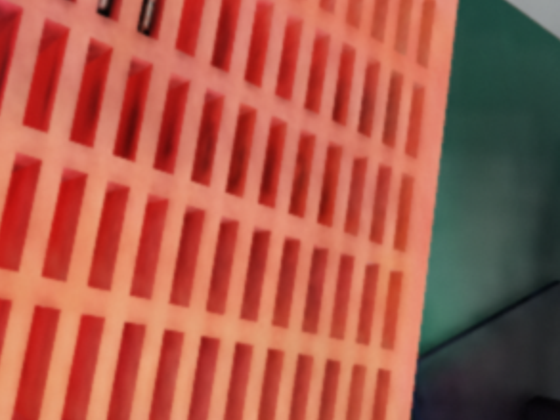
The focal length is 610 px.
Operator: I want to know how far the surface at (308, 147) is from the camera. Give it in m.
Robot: 0.284m.
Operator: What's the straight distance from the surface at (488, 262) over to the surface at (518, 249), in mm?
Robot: About 39mm.
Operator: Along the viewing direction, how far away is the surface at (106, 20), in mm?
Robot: Maybe 216mm.
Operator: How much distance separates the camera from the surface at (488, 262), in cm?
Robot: Approximately 45.6cm.
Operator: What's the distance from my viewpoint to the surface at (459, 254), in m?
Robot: Roughly 0.435m.
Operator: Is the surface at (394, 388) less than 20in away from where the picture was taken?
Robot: yes
